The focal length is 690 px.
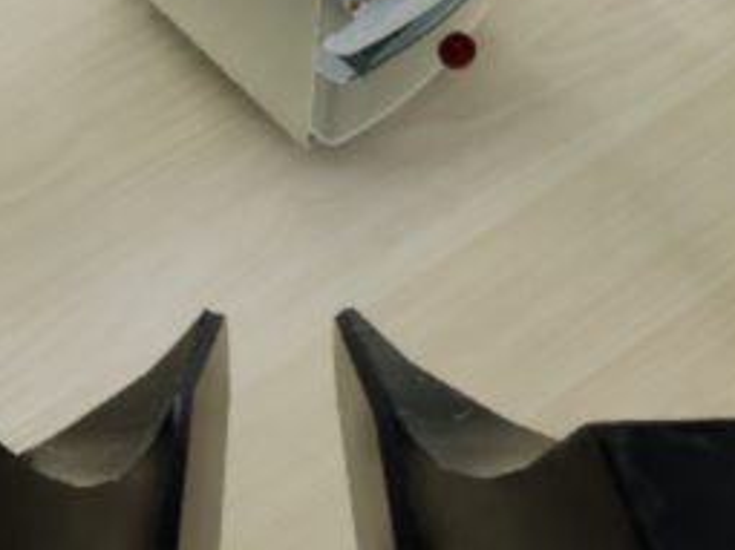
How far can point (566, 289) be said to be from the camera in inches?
13.40

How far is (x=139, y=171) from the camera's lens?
0.331m

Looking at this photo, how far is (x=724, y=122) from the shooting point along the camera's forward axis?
0.373 m

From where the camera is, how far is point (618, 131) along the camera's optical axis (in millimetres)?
366

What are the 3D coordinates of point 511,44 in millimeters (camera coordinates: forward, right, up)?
(373, 74, 123)

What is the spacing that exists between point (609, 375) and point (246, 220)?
18.0 centimetres

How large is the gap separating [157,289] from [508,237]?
0.170m

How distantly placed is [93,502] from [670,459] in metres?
0.041

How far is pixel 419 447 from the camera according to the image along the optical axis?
7.6 cm

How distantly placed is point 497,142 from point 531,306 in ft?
0.277

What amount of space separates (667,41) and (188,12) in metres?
0.250

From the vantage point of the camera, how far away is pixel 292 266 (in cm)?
32.7

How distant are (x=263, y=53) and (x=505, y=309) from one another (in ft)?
0.527

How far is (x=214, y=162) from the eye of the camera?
0.336 m

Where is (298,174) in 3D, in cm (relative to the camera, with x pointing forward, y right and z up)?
(34.0, -3.6, 5.1)

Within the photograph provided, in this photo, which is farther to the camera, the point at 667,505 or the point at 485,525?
the point at 485,525

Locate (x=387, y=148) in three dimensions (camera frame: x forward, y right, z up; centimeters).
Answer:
(34.9, 0.9, 6.5)

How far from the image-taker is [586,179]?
14.03 inches

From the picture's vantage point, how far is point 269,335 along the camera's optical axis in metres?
0.318
